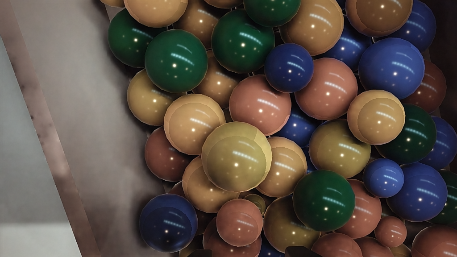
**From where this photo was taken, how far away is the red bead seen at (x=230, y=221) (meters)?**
0.127 m

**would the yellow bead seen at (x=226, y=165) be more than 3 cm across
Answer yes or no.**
no

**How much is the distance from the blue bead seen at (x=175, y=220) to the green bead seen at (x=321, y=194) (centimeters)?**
3.9 cm

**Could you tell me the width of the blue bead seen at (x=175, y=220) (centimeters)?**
1.6 cm

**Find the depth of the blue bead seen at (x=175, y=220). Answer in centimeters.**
13.0 cm

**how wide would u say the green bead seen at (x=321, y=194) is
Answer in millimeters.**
16 mm

